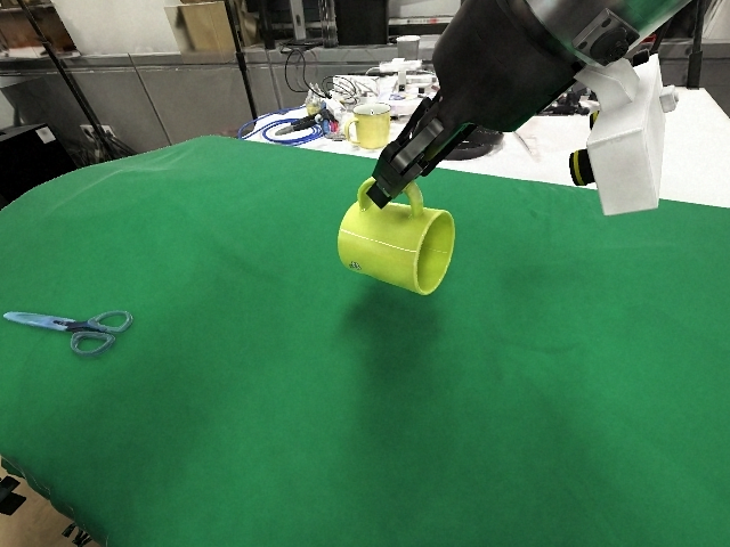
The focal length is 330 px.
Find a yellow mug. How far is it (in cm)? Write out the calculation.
Pixel: (367, 137)
Opposite edges: (367, 102), (367, 149)
Span in pixels = 149 − 102 = 47 px
Actual span ≈ 12.4 cm
Depth = focal length × actual span / span in pixels = 330 × 12.4 / 47 = 87.1 cm
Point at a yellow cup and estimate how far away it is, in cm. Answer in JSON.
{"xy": [403, 235], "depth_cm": 29.8}
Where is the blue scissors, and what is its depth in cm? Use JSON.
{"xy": [83, 333], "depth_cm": 39.1}
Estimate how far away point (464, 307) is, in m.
0.396
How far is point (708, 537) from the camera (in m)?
0.229
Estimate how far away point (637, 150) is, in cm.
13.9
